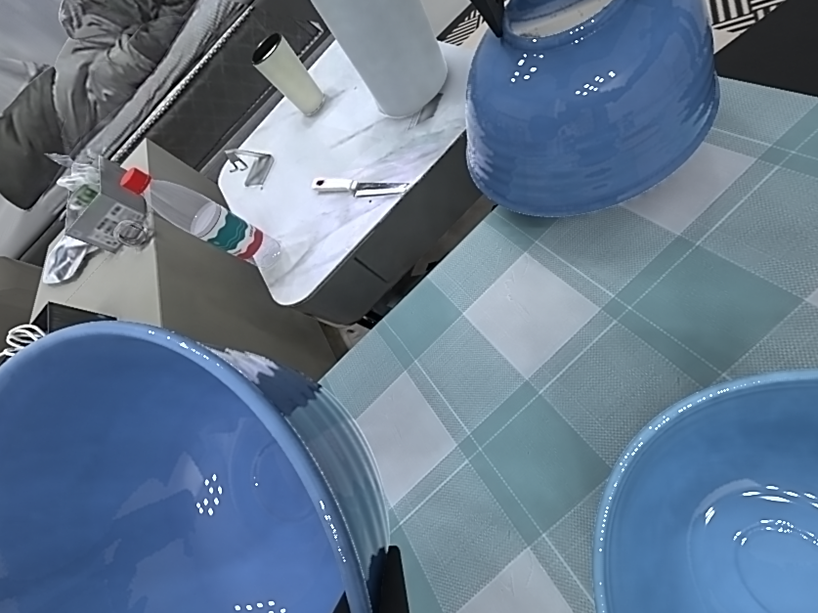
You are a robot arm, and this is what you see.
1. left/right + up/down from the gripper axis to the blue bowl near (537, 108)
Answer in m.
You'd move 0.077m to the right and 0.174m up.
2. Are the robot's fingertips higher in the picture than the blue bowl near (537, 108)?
No.
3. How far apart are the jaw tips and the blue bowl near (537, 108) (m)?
About 0.221m straight-line.
